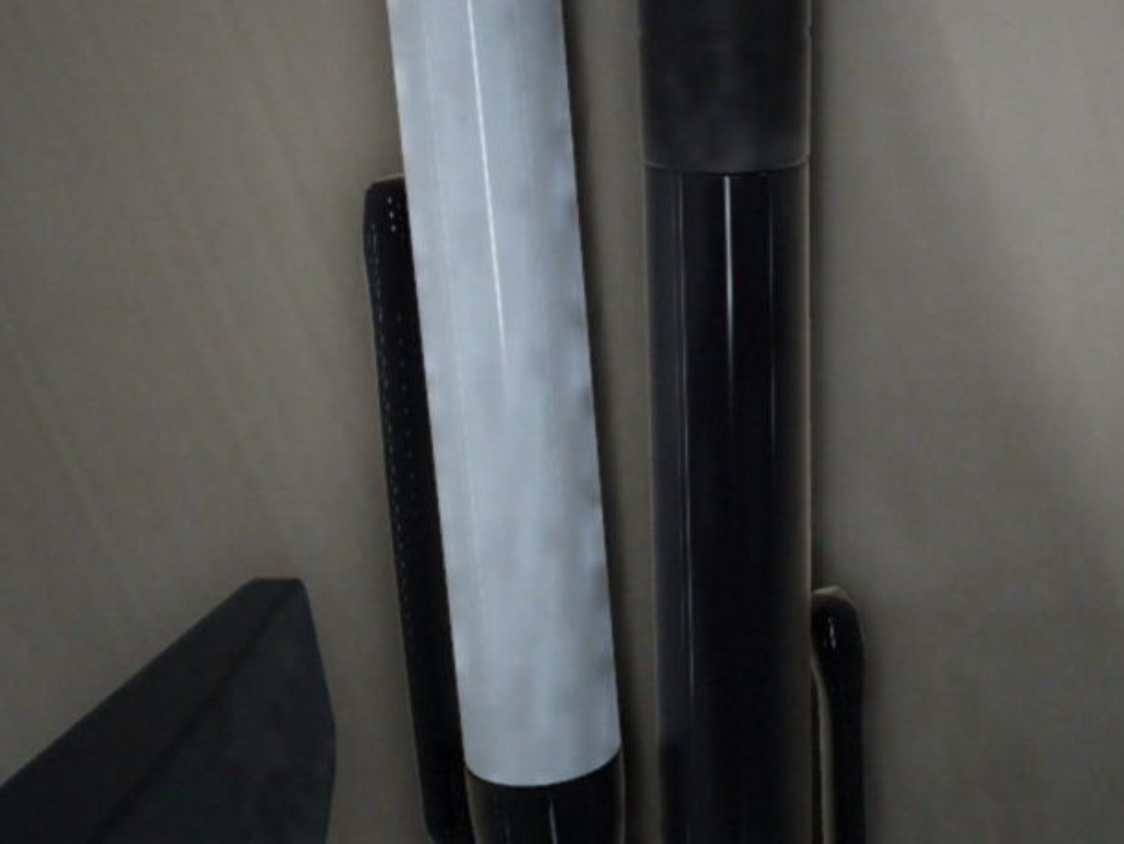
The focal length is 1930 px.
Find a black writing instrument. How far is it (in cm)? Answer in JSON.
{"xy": [712, 229], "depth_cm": 11.8}
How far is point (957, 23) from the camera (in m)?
0.127
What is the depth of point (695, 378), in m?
0.121
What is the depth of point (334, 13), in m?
0.126
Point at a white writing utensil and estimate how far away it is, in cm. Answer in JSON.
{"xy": [511, 620], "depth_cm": 12.5}
